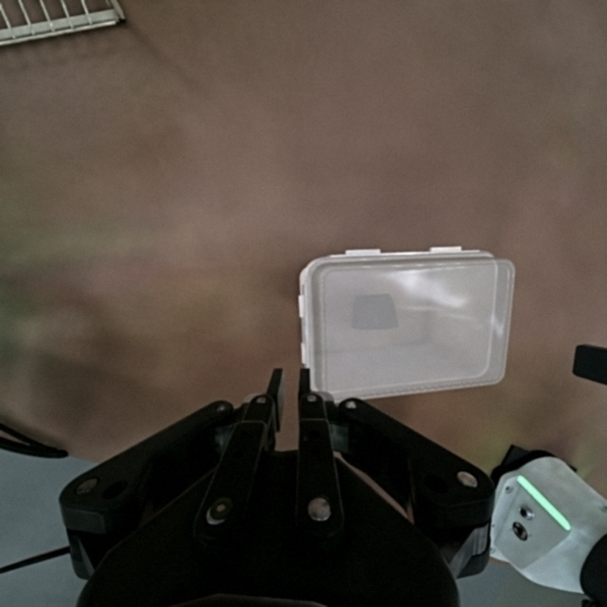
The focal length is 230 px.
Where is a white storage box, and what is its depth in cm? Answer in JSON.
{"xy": [405, 346], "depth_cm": 23.1}
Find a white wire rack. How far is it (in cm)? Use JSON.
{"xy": [63, 23], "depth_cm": 25.5}
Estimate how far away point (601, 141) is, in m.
0.37
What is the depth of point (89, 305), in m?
0.31
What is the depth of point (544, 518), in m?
0.38
